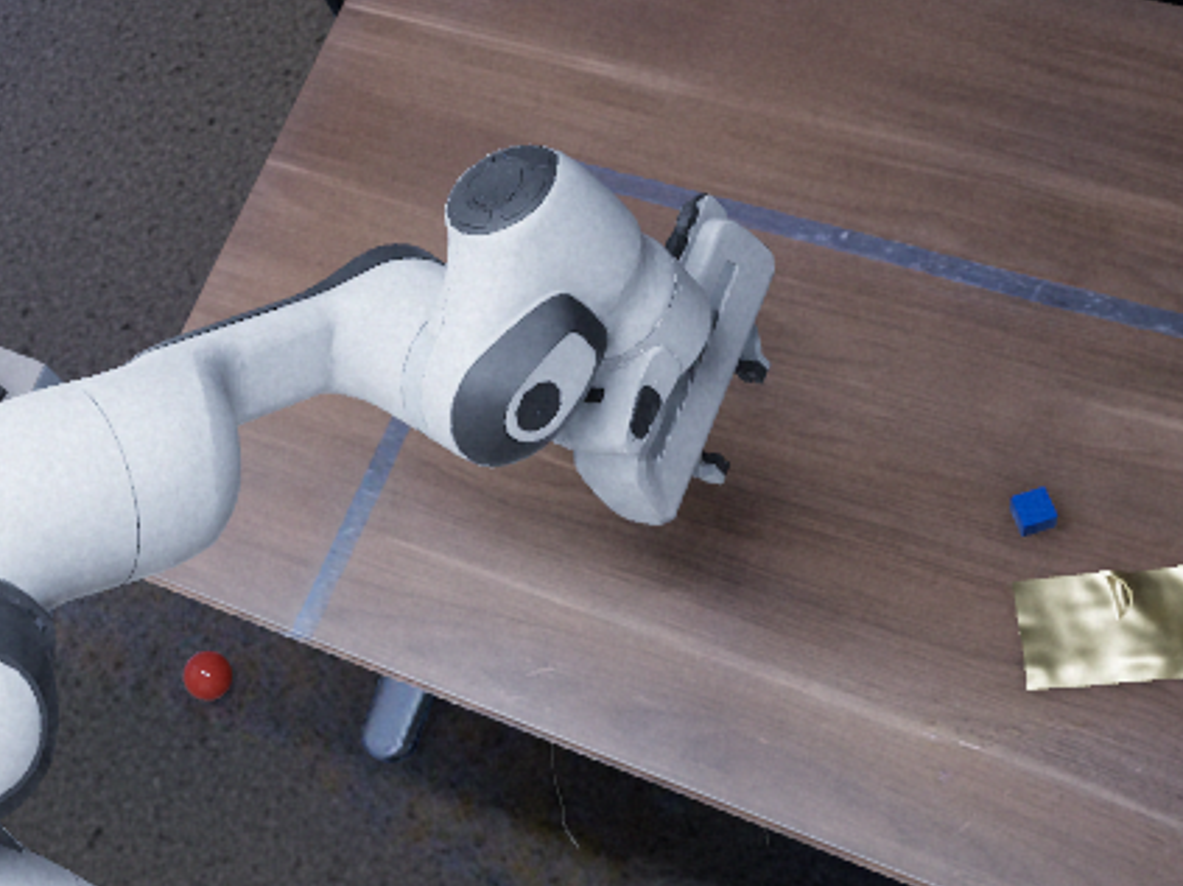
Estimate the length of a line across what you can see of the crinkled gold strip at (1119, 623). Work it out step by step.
Real size ≈ 8.1 cm
Opposite edges: (1115, 570), (1124, 681)
Size in the image = √((1124 - 1115)² + (681 - 570)²) = 111 px
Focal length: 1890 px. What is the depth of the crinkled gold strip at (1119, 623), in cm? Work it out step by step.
Depth = focal length × real size / size in the image = 1890 × 8.1 / 111 = 137.9 cm
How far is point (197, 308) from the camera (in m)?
1.663
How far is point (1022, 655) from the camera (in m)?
1.369
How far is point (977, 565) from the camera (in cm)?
140.1
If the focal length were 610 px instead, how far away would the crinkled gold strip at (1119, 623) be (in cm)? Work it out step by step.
Depth = focal length × real size / size in the image = 610 × 8.1 / 111 = 44.5 cm
